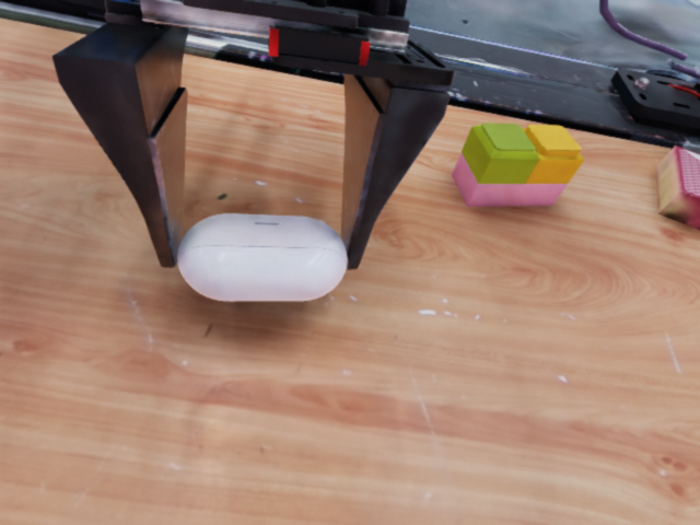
Prompt: Estimate the true distance between pixel column 613, row 304 and the white charging case located at column 313, row 247.
Response: That's roughly 179 millimetres.

Prompt: Please report the distance between the lens and the white charging case located at column 313, row 247.
Response: Depth: 166 millimetres.

Prompt: depth of pixel column 416, row 203
Response: Approximately 263 millimetres.

Prompt: Of pixel column 613, row 304 and pixel column 663, row 174, is the latter farther from the camera? (yes/no)
Response: yes

Prompt: Can you tell how far pixel column 491, row 234 is from the camera?
Response: 256 millimetres or so.

Prompt: Find the depth of pixel column 294, row 152.
Response: About 278 millimetres from the camera.

Prompt: Camera-to-pixel column 62, row 230 range?
Response: The depth is 210 millimetres.

Prompt: Guess how far pixel column 211, row 6 is from the lens.
Response: It's about 115 millimetres away.

